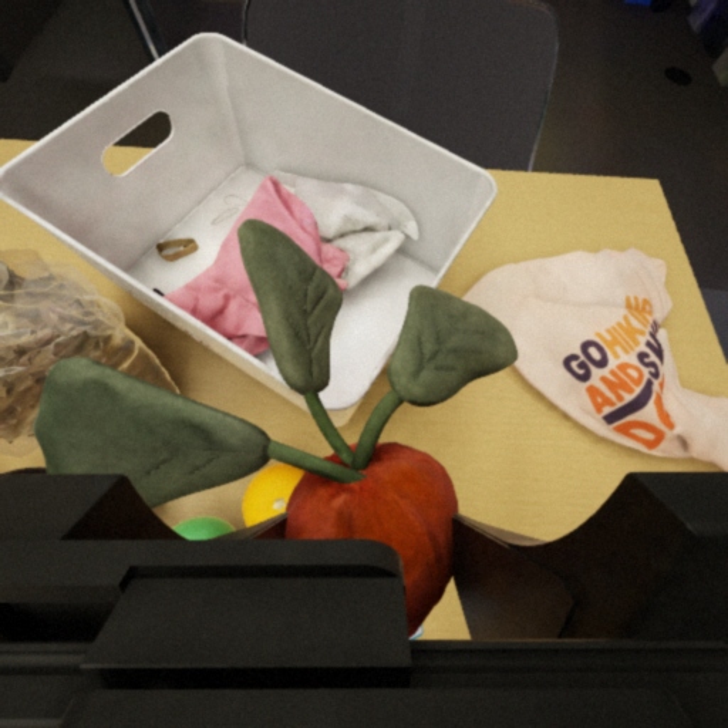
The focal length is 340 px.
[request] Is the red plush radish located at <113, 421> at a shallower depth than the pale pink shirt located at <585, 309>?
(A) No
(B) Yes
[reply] (B) Yes
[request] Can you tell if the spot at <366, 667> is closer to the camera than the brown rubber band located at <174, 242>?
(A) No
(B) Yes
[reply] (B) Yes
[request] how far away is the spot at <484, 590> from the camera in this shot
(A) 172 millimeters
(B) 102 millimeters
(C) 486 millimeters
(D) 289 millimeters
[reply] (B) 102 millimeters
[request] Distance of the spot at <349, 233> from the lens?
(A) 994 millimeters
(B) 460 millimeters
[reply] (B) 460 millimeters
